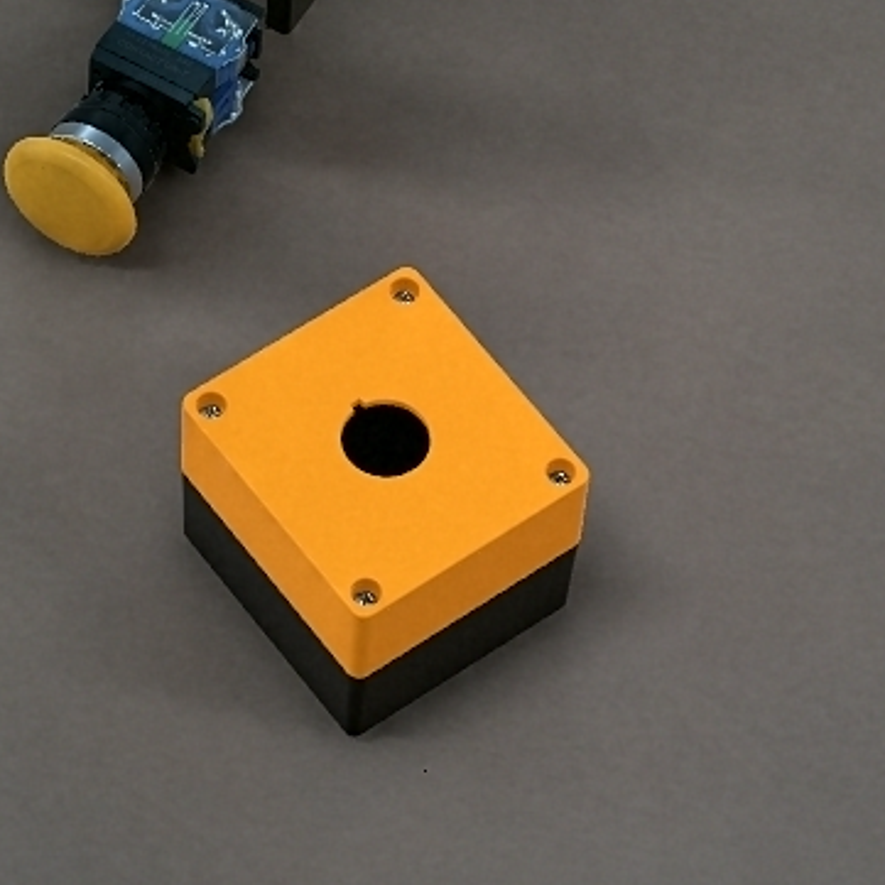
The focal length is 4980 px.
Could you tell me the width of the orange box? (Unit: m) 0.09 metres
